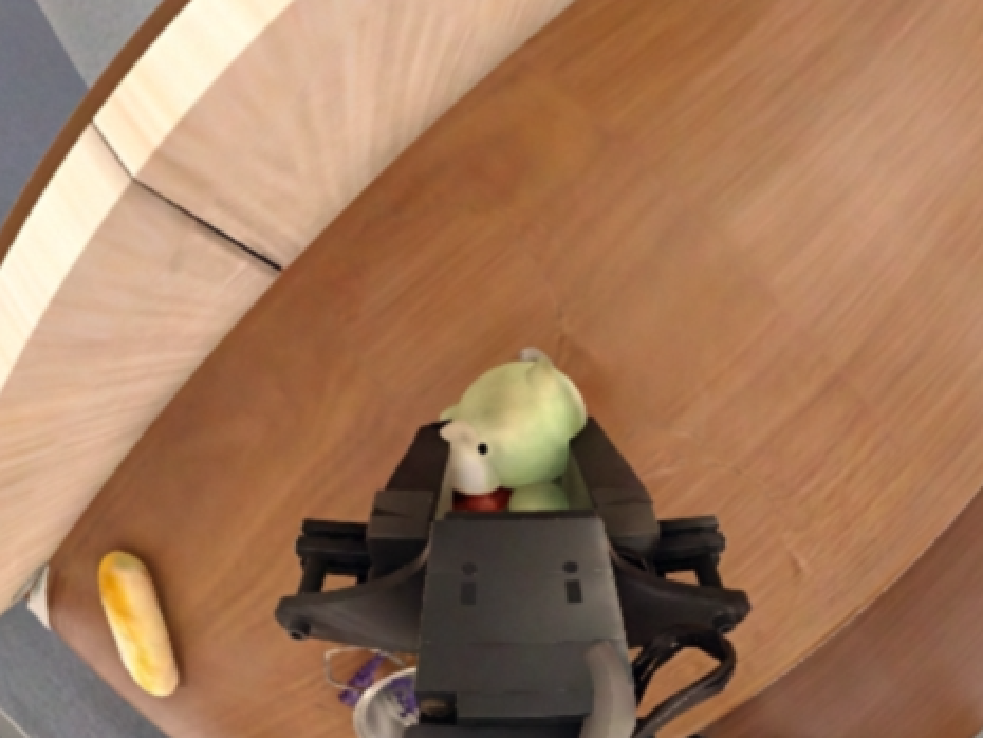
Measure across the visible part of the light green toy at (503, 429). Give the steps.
Physical span ≈ 3.7 cm
Edge pixels: (440, 429), (580, 429)
Apparent span = 580 − 440 = 140 px
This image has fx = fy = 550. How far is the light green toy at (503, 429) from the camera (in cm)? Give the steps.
Depth = focal length × physical span ÷ apparent span = 550 × 3.7 ÷ 140 = 14.5 cm
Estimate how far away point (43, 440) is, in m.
0.12
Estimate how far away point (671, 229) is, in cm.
21.2
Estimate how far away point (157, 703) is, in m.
0.24
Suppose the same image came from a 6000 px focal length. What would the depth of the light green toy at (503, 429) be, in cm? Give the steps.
Depth = focal length × physical span ÷ apparent span = 6000 × 3.7 ÷ 140 = 158.6 cm
